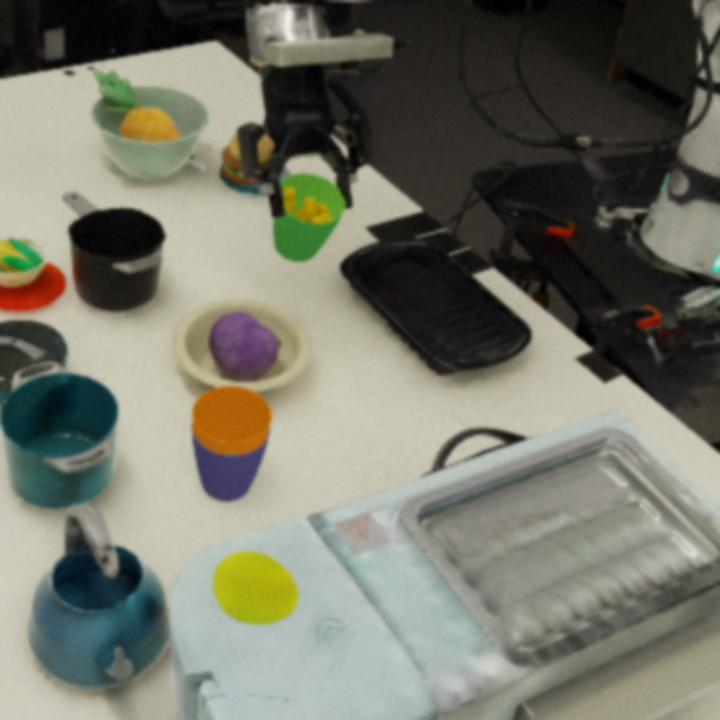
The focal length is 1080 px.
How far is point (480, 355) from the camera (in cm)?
127.1
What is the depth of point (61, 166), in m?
1.58
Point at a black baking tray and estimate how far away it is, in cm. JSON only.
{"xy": [414, 288], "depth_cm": 140.7}
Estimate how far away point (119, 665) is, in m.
0.84
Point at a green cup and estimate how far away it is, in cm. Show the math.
Location: (296, 233)
Edges: (299, 261), (317, 175)
Apparent size = √((317 - 299)² + (261 - 175)²) = 88 px
True size ≈ 9.8 cm
Depth = focal length · true size / apparent size = 1080 · 9.8 / 88 = 120.3 cm
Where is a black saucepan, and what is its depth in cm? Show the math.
Location: (132, 237)
Edges: (71, 255), (162, 244)
Apparent size = √((162 - 71)² + (255 - 244)²) = 92 px
True size ≈ 10.9 cm
Depth = focal length · true size / apparent size = 1080 · 10.9 / 92 = 128.0 cm
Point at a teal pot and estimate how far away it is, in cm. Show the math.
Location: (71, 455)
Edges: (59, 364), (59, 509)
Apparent size = 509 - 364 = 145 px
True size ≈ 14.4 cm
Depth = focal length · true size / apparent size = 1080 · 14.4 / 145 = 107.3 cm
